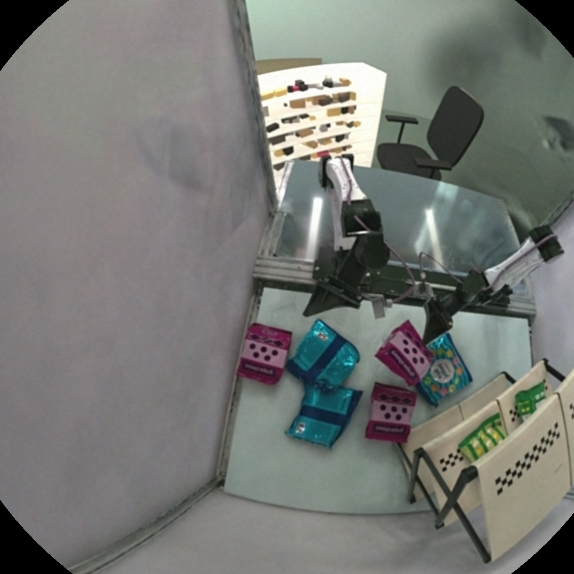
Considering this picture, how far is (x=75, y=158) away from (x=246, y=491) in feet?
2.847

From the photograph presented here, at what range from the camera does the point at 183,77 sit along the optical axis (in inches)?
11.17

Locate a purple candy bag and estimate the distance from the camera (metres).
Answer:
(383, 406), 0.599 metres

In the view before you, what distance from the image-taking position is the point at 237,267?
719 millimetres

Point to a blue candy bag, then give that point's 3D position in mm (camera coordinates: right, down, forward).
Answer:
(312, 358), at (72, 206, 698)

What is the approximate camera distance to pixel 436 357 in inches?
26.33

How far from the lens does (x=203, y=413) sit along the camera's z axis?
0.554m

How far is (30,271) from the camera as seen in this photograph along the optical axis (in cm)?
14.1

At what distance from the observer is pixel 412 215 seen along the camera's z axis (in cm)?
94.1

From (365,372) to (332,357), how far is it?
4.93 inches

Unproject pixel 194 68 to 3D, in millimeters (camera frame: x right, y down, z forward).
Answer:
(-166, -384, 300)

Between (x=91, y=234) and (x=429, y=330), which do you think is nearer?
(x=91, y=234)

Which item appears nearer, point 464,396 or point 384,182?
point 464,396

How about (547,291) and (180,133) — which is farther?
(547,291)

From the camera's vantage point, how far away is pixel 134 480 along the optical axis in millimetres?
272

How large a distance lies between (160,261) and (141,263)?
1.79 inches

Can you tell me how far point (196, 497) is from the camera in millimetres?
453

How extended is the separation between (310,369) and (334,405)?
0.420ft

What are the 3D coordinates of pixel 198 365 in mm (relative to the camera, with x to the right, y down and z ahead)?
(-201, 177, 523)
